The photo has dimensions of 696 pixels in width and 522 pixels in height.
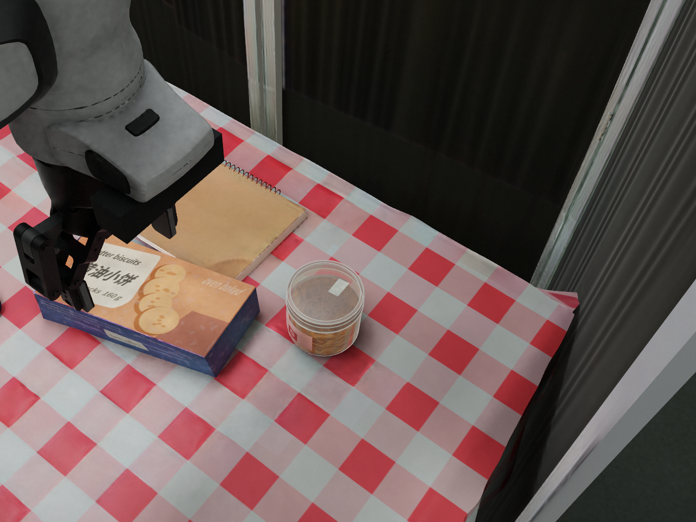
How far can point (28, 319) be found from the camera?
0.833m

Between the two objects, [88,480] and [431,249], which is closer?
[88,480]

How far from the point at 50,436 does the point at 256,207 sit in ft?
1.145

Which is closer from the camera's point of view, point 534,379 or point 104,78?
point 104,78

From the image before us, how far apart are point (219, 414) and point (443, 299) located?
0.933 feet

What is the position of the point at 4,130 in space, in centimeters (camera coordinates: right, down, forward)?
(-45.1, -17.1, 100.0)

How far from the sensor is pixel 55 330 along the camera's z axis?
0.825 meters

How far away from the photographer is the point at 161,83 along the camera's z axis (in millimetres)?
464

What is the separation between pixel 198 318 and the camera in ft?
2.588

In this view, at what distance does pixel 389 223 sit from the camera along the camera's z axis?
942 millimetres

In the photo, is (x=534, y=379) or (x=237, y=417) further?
(x=534, y=379)

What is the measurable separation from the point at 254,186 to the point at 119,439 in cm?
35.0

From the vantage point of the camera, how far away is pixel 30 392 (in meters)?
0.782

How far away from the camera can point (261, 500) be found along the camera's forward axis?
73.0 centimetres

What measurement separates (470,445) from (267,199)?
1.257ft

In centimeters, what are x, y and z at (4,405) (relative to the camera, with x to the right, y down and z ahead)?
(-34.9, 14.7, 77.3)

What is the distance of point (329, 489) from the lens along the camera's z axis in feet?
2.429
